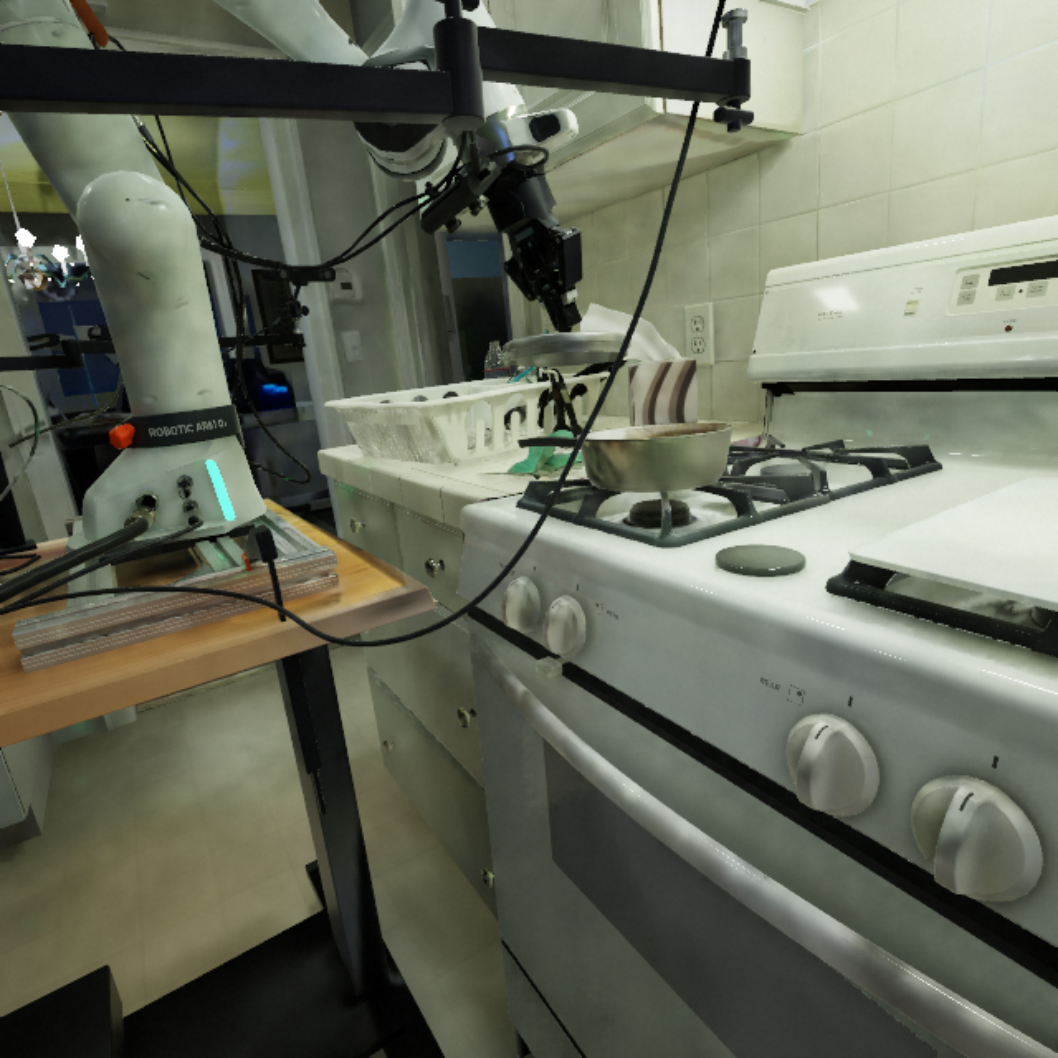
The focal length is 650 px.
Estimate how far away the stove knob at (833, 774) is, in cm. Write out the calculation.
True span ≈ 5.5 cm
Edge pixels: (833, 716), (833, 814)
Span in the image = 814 − 716 = 98 px
Depth = focal length × true span / span in the image = 650 × 5.5 / 98 = 36.5 cm
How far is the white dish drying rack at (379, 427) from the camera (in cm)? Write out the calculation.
True span ≈ 37.3 cm
Edge pixels: (353, 438), (553, 411)
Span in the image = √((553 − 353)² + (438 − 411)²) = 202 px
Depth = focal length × true span / span in the image = 650 × 37.3 / 202 = 120.0 cm
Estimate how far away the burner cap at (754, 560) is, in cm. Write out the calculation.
True span ≈ 6.6 cm
Edge pixels: (714, 560), (806, 560)
Span in the image = 806 − 714 = 92 px
Depth = focal length × true span / span in the image = 650 × 6.6 / 92 = 46.6 cm
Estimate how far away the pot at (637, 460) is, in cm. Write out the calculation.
True span ≈ 14.7 cm
Edge pixels: (581, 457), (726, 457)
Span in the image = 726 − 581 = 145 px
Depth = focal length × true span / span in the image = 650 × 14.7 / 145 = 65.9 cm
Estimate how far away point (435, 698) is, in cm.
116.8
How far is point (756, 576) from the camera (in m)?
0.471
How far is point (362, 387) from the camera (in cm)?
244.6
